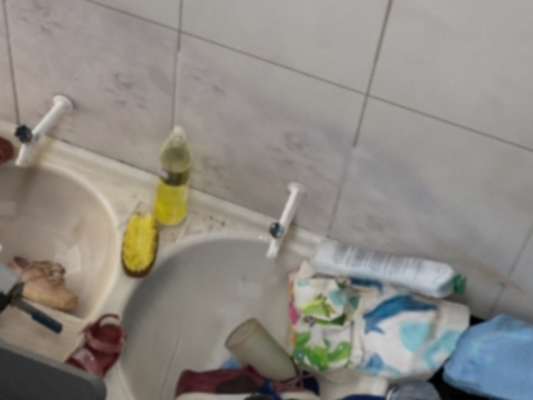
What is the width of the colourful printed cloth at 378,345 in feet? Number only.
0.5

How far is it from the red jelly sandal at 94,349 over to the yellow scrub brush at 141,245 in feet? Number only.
0.7

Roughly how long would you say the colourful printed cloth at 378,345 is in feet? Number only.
1.0

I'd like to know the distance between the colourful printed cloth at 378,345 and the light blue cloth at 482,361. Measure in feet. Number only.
0.6

